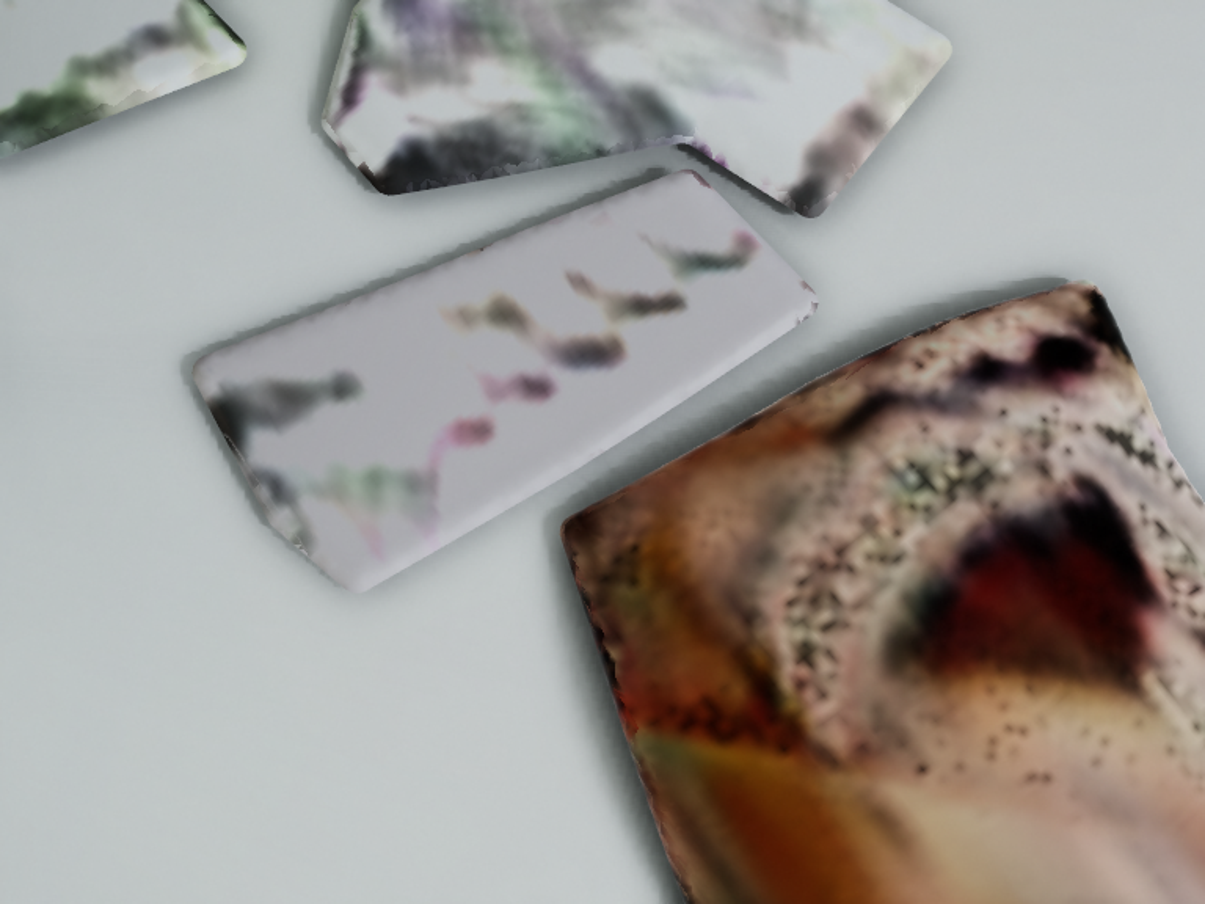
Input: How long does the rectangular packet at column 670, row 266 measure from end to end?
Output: Probably 130 millimeters.
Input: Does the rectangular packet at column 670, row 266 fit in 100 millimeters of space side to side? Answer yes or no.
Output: yes
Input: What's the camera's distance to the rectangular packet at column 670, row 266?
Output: It's roughly 259 millimeters from the lens.
